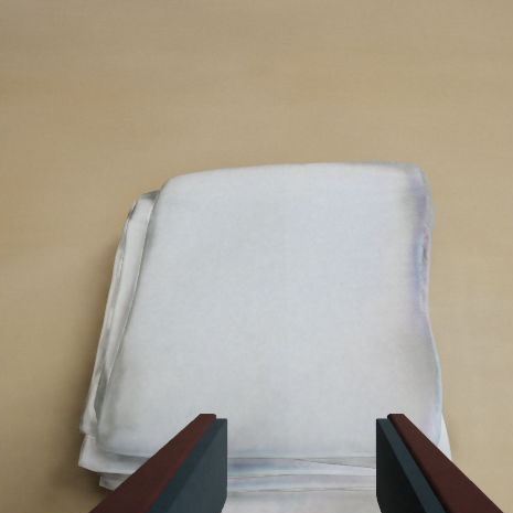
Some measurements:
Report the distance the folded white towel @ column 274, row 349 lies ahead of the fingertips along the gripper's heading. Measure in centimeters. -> about 10.0 cm
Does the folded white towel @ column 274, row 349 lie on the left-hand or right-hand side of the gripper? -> left
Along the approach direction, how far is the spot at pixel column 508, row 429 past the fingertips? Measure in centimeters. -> about 14.5 cm
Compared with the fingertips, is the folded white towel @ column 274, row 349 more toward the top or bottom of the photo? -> top
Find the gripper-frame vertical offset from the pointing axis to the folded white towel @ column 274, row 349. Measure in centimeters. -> up by 1.3 cm
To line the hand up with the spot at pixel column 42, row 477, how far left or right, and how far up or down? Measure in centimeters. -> left by 13.1 cm, down by 5.3 cm
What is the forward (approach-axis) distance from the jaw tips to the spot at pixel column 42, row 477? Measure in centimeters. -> about 11.8 cm
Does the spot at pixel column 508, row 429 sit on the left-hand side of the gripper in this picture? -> no
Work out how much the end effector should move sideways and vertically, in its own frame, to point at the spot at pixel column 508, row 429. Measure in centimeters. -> right by 11.3 cm, down by 3.8 cm
